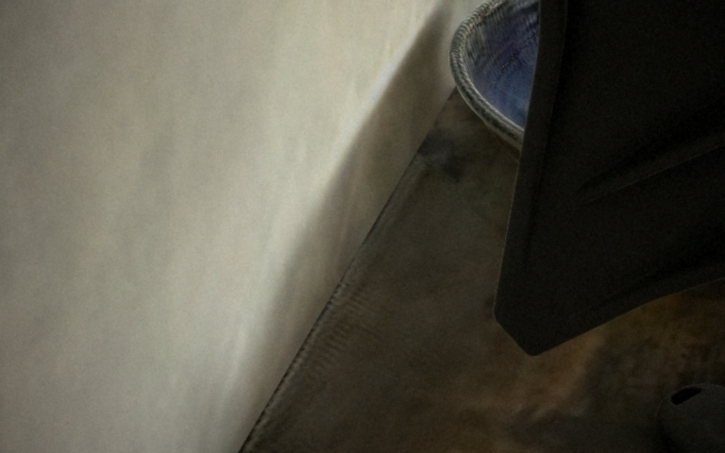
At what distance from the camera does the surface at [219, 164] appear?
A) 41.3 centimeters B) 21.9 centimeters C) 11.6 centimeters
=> A) 41.3 centimeters
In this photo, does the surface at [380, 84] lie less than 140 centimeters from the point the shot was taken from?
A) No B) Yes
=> B) Yes
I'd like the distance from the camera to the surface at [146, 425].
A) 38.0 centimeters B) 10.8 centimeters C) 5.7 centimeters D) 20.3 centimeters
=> A) 38.0 centimeters
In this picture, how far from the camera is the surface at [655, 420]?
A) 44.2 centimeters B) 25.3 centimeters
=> A) 44.2 centimeters
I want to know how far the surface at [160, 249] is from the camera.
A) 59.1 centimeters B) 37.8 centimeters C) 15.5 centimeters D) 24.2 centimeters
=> B) 37.8 centimeters
